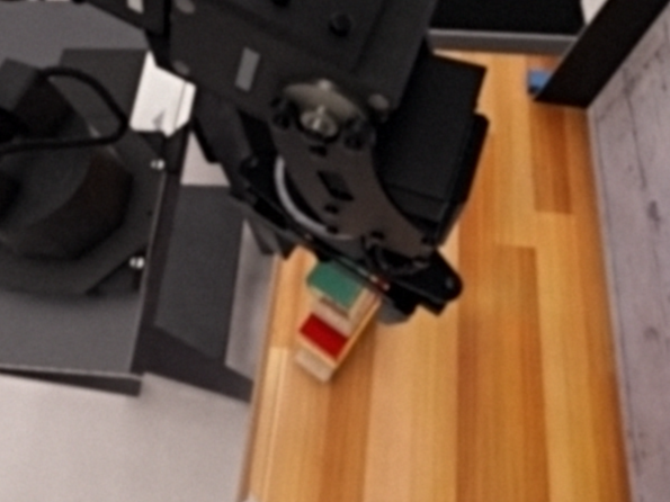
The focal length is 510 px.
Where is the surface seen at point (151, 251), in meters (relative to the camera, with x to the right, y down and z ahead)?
(-0.150, -0.001, 0.410)

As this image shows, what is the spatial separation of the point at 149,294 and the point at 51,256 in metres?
0.078

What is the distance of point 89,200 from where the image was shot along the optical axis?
1.136 feet

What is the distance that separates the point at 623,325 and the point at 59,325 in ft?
1.376

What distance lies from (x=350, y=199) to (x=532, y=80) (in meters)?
0.405

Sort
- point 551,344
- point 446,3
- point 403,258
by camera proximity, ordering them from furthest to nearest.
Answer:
point 446,3
point 551,344
point 403,258

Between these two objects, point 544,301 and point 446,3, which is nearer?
point 544,301

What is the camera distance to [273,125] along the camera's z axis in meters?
0.104

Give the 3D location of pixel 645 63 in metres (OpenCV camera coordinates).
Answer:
(0.223, -0.137, 0.373)

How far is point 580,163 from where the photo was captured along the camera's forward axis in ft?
1.480

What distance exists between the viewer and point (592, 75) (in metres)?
0.425

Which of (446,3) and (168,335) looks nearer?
(168,335)

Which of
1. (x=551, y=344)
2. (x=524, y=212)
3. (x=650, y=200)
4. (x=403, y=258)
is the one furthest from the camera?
(x=524, y=212)

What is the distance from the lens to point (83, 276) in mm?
379

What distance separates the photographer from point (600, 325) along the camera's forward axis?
0.408 metres

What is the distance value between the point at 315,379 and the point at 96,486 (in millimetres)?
851

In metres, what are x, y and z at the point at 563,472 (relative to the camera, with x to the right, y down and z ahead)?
(0.153, 0.147, 0.378)

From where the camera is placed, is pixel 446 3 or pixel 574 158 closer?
pixel 574 158

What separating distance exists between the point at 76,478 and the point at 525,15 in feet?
3.882

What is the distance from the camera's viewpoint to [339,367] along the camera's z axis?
1.313 feet

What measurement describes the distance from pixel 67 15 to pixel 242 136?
0.284 meters

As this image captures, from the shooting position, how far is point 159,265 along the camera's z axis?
424mm

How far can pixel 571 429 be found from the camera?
1.267 ft
